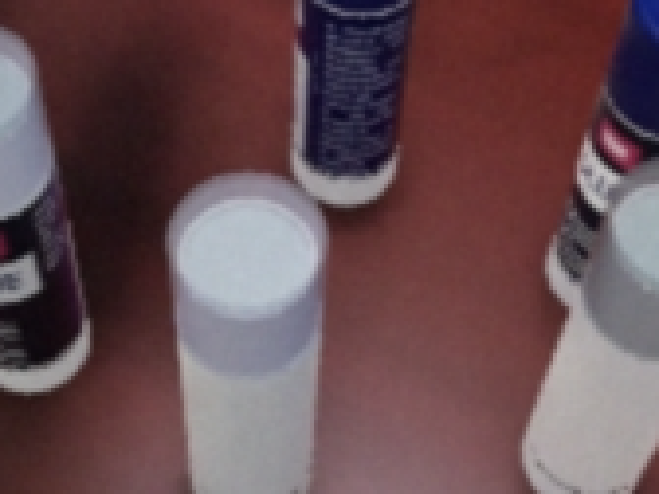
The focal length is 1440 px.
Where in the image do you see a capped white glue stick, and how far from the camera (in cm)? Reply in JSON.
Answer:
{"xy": [598, 390], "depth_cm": 25.7}

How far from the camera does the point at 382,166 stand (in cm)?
33.0

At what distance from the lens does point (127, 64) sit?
0.359 metres

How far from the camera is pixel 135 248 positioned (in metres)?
0.331

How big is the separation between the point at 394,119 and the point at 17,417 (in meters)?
0.104

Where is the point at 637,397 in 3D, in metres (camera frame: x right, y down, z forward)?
(0.054, 0.026, 0.254)

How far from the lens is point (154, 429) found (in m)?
0.308

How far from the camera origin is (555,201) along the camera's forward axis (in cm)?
34.2

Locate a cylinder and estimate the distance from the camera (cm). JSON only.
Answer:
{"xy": [245, 248], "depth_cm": 22.2}

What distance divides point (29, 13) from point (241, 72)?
58 millimetres

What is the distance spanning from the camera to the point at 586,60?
36.5cm

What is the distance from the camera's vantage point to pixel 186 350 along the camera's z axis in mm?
241

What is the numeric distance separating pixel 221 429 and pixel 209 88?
0.123m

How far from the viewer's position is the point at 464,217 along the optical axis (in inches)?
13.34

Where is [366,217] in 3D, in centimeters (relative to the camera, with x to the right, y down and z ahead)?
(0.9, -0.7, 33.8)
